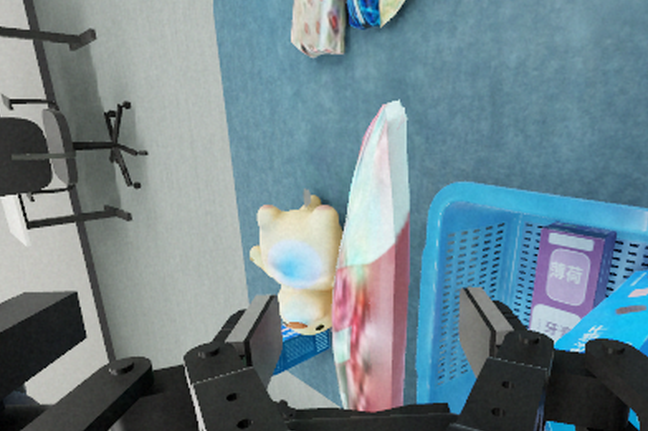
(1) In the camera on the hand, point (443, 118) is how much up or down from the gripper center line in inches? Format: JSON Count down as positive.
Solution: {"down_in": -3.0}
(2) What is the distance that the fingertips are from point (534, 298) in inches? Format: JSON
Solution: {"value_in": 11.8}
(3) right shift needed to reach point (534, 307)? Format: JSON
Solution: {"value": true}
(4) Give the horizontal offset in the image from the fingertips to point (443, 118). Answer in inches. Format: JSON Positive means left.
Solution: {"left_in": -3.4}
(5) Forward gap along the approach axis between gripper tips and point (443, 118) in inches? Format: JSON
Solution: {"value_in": 14.2}
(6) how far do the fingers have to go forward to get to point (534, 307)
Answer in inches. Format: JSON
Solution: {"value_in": 9.3}
